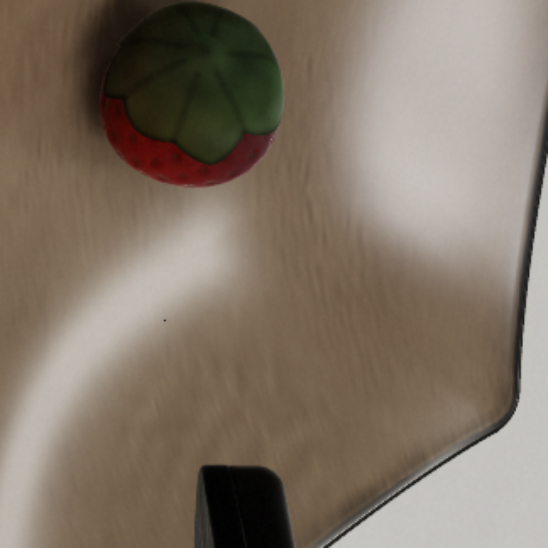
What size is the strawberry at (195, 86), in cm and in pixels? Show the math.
Real size ≈ 3.2 cm
Endpoints: (164, 182), (222, 7)
Size in pixels = √((222 - 164)² + (182 - 7)²) = 184 px
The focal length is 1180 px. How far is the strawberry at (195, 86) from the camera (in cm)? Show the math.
Distance from the camera = focal length · real size / size in pixels = 1180 · 3.2 / 184 = 20.5 cm
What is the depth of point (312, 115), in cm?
25.5
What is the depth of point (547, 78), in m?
0.269
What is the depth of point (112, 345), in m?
0.236
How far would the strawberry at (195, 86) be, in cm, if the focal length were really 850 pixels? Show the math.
Distance from the camera = focal length · real size / size in pixels = 850 · 3.2 / 184 = 14.8 cm
